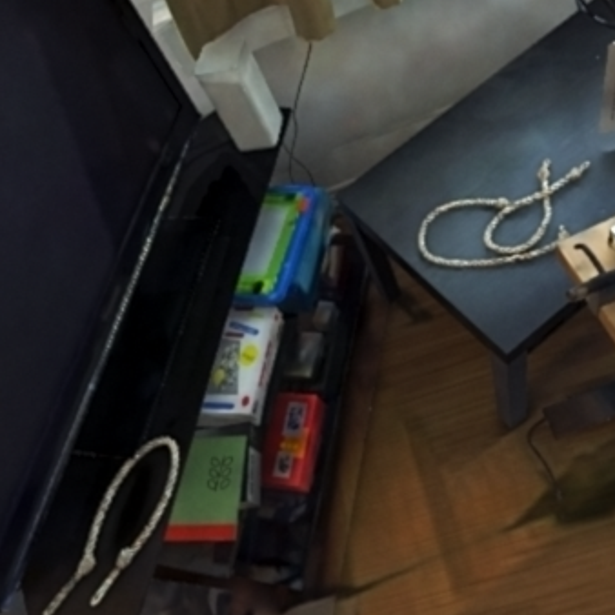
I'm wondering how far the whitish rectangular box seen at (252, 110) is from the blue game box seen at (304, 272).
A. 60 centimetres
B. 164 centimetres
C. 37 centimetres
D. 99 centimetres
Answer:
C
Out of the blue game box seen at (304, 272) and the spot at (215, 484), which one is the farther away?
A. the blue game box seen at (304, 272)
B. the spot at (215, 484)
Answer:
A
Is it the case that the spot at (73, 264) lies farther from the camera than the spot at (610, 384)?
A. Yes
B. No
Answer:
B
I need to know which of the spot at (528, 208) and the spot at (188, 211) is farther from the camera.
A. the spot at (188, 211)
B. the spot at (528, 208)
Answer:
A
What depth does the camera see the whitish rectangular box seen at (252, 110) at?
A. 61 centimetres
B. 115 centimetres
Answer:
B
